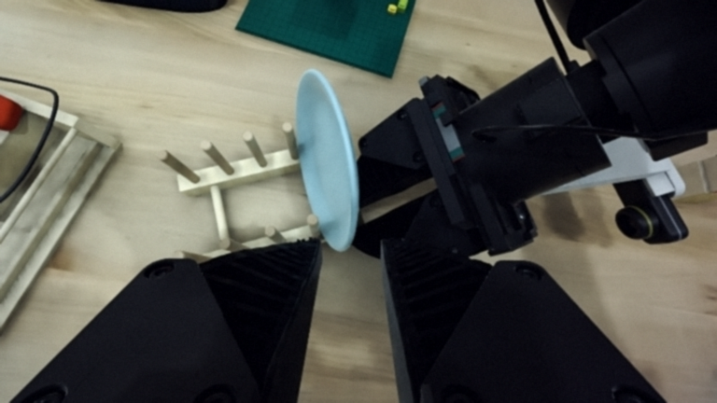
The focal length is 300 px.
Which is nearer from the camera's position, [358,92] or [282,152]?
[282,152]

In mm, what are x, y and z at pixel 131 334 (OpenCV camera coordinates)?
(-47, 28, 62)

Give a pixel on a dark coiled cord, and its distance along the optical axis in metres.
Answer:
(54,108), 0.200 metres

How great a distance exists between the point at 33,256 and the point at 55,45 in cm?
19.3

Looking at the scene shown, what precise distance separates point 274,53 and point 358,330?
0.265 m

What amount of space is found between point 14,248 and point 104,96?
13.8 cm

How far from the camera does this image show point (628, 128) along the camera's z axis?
0.122 meters

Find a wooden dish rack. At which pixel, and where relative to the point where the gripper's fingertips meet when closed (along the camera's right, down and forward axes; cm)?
(279, 162), offset (-6.1, -4.7, 11.2)

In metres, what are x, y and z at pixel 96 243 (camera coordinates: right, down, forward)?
(-0.204, 0.033, 0.232)

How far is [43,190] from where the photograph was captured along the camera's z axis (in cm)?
23.4

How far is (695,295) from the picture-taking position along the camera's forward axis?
10.45 inches

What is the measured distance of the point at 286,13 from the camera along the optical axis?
298 mm

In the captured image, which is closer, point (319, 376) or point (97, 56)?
point (319, 376)

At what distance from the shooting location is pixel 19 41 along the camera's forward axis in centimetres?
26.9

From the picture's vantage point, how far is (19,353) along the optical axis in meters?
0.210

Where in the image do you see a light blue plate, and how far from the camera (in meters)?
(333,157), 0.186 meters

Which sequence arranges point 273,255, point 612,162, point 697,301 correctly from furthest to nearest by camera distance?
1. point 697,301
2. point 612,162
3. point 273,255

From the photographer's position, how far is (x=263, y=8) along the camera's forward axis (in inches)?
11.69

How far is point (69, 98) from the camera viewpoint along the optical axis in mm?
260

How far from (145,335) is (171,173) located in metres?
0.227
